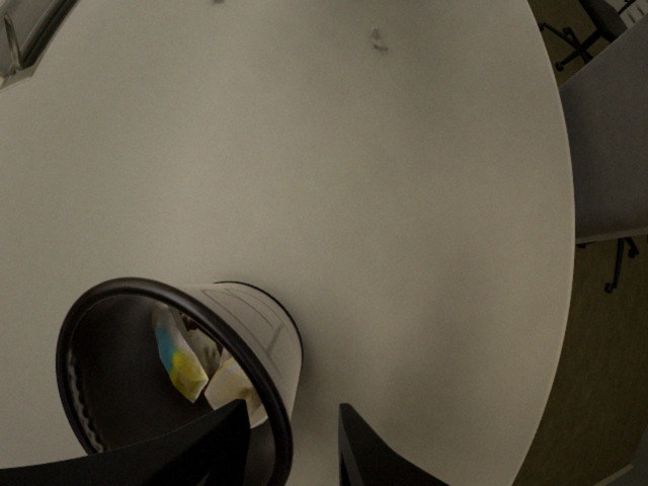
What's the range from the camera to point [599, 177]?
16.6 centimetres
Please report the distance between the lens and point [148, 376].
12.0 centimetres
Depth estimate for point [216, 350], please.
12.9 centimetres
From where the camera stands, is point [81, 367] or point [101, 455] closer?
Point [101, 455]
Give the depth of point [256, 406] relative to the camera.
12.0 centimetres
